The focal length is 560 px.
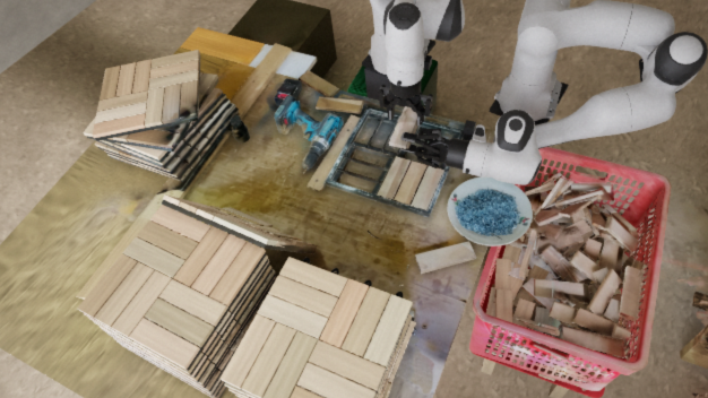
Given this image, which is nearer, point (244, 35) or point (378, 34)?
point (378, 34)

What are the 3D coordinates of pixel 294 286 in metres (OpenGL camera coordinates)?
(-0.126, -0.186, -1.190)

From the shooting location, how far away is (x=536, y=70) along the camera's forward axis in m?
1.511

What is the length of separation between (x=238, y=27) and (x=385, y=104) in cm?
154.1

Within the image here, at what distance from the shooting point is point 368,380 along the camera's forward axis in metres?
1.063

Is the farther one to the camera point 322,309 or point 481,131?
point 481,131

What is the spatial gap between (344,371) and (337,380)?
21 mm

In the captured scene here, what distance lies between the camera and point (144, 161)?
1.586 metres

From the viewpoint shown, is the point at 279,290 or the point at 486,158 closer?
the point at 279,290

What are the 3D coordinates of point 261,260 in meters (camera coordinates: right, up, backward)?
(-0.203, -0.136, -1.230)

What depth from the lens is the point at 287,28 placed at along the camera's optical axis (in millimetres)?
2695

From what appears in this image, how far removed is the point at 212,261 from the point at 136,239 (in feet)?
0.647

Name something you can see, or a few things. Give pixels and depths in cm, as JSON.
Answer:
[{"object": "light wood block", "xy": [403, 124], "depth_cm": 147.7}, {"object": "wooden panel", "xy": [175, 80], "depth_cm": 162.0}, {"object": "red plastic basket", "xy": [659, 199], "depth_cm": 157.4}, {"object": "light wood panel", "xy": [225, 319], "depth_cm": 116.8}, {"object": "blue cordless drill", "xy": [320, 143], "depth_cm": 163.6}]

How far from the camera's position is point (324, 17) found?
8.995 ft

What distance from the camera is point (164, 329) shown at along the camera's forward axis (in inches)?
44.65

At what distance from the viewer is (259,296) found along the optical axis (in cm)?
127.8

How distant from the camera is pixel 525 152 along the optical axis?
4.434 feet

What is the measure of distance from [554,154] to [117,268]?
124.9 cm
